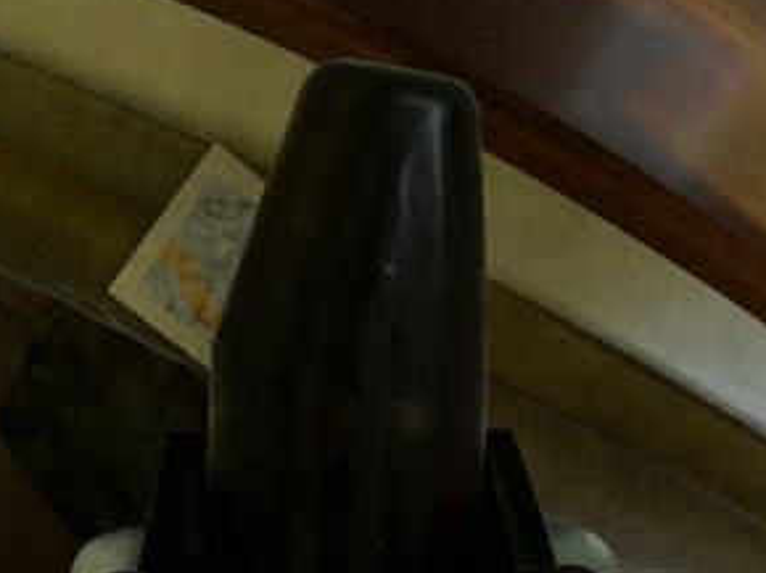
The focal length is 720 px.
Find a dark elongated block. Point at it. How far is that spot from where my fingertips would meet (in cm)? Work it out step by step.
Where the fingertips would meet: at (339, 454), depth ≈ 14.9 cm
Dark elongated block: at (392, 542), depth ≈ 11.6 cm
Ahead = object depth - fingertip depth = 11.6 - 14.9 = -3.3 cm
Right of the fingertips ≈ 0.7 cm
Down from the fingertips ≈ 0.9 cm
Straight-line distance = √(ahead² + right² + down²) = √((-3.3)² + 0.7² + 0.9²) = 3.5 cm
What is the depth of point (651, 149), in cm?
23.1
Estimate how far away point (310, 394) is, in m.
0.118
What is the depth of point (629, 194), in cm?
23.8
